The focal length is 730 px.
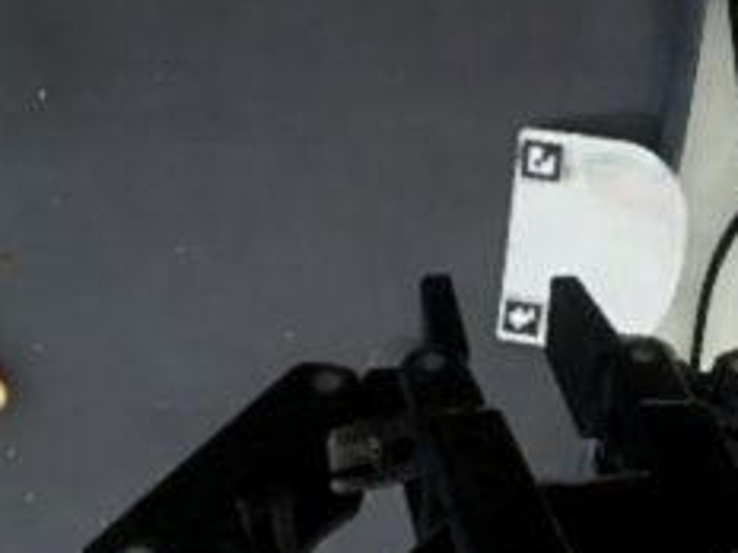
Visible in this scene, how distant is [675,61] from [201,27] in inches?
9.04

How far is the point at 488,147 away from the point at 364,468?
0.839ft

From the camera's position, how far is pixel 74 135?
13.35 inches

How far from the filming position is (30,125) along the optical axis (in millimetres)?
335

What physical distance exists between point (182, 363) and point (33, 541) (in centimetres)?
20.7

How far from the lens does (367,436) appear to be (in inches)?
4.66

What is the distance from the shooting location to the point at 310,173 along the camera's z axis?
353 mm

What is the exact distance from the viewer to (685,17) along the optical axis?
311 millimetres

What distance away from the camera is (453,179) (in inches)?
14.05

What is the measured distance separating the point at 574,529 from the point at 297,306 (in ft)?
0.998

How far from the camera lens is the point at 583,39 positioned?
0.327 meters

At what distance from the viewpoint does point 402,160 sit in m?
0.352

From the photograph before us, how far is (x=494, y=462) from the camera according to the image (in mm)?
91

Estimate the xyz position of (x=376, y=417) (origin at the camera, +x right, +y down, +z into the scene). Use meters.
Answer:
(0.001, 0.023, 0.118)

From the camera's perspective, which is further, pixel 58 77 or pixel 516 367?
pixel 516 367

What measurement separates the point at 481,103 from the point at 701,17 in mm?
114

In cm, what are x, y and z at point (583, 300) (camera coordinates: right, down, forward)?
(4.6, 0.5, 15.1)

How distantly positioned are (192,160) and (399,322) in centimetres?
13.9

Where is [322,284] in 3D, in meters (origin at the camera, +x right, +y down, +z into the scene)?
(-0.024, 0.004, 0.380)
